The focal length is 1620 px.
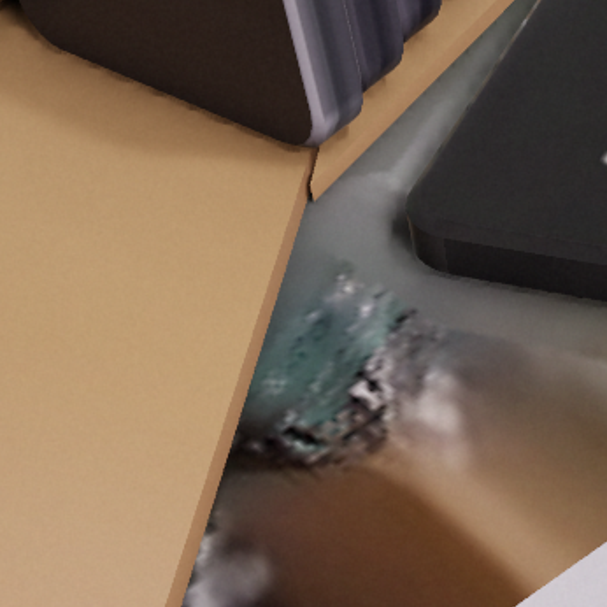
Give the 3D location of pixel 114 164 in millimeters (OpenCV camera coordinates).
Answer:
(-34, -25, 291)

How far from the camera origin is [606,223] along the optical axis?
9.42 inches

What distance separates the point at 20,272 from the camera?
0.271 meters

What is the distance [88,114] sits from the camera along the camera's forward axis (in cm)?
30.5

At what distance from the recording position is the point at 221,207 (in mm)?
273

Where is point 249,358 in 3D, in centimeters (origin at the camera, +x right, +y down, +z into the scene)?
(-0.8, 0.8, 24.5)

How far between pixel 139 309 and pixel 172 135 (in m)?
0.048

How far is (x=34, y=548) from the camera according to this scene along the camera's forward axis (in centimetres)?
22.1

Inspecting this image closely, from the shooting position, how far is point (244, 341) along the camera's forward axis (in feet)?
0.806

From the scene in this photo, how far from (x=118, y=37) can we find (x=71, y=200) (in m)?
0.037

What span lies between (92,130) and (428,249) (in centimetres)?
8.0

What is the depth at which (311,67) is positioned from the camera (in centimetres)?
26.3

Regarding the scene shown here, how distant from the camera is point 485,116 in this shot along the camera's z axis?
10.52 inches

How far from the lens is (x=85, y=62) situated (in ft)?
1.052

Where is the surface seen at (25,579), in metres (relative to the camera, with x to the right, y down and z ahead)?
(-0.038, 0.037, 0.217)
